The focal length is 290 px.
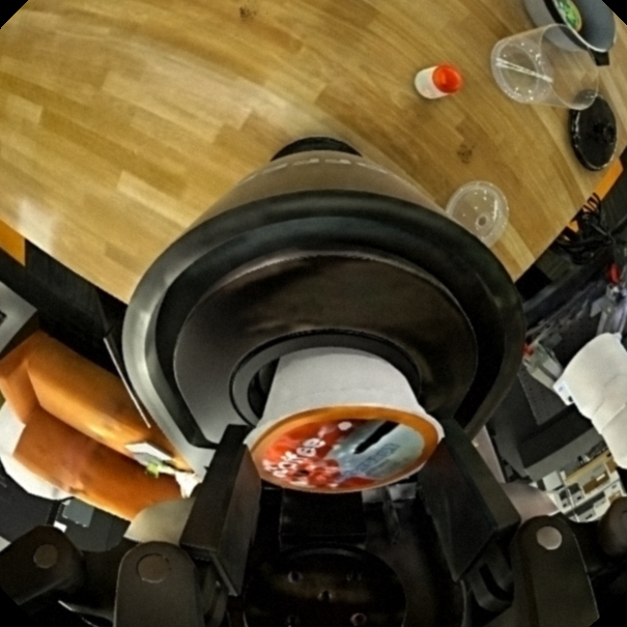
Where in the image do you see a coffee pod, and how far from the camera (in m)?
[383, 439], 0.059 m

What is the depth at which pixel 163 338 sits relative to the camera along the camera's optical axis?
7.3 cm

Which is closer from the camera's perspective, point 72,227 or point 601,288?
point 72,227

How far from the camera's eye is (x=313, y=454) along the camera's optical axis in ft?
0.200

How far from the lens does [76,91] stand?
197 millimetres

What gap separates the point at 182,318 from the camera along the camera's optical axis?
0.226 ft

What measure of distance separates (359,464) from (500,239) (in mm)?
381

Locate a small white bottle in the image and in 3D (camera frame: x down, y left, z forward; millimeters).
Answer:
[421, 79], at (-229, -106, 205)

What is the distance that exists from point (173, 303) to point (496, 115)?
1.219 ft

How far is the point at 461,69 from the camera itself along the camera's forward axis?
0.205m

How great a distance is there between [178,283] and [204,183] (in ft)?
0.934

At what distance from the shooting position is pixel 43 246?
32.3 centimetres

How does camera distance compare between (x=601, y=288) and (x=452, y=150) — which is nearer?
(x=452, y=150)

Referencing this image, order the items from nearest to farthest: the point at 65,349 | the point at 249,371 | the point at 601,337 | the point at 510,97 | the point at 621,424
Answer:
1. the point at 249,371
2. the point at 510,97
3. the point at 621,424
4. the point at 601,337
5. the point at 65,349

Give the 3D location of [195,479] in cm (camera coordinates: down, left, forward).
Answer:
(104.7, 74.3, 151.9)

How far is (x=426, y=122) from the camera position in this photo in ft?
0.814

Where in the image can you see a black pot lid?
(596, 138)

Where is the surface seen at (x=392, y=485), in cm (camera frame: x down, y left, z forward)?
(8.5, -3.9, 12.3)

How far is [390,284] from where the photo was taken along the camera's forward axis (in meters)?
0.056

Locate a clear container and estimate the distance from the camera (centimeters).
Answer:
(516, 72), 16.1 centimeters

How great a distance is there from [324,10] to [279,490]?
392 mm

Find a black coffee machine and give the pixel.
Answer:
[222, 316]
